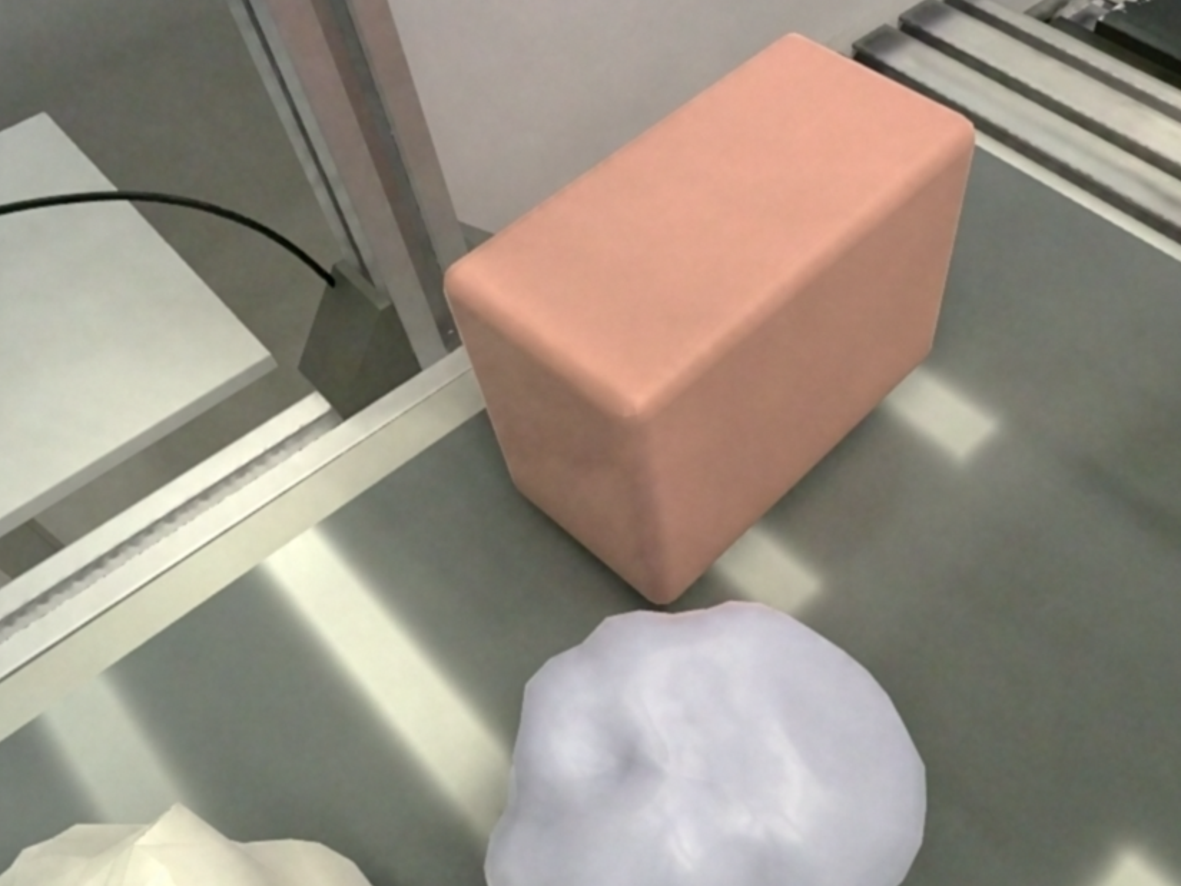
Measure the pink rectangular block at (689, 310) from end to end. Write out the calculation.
Actual span ≈ 15.0 cm
Edge pixels: (513, 480), (916, 92)
Span in the image = √((916 - 513)² + (480 - 92)²) = 559 px
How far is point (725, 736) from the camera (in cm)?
19.0
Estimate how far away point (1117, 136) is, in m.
0.409
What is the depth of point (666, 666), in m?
0.200
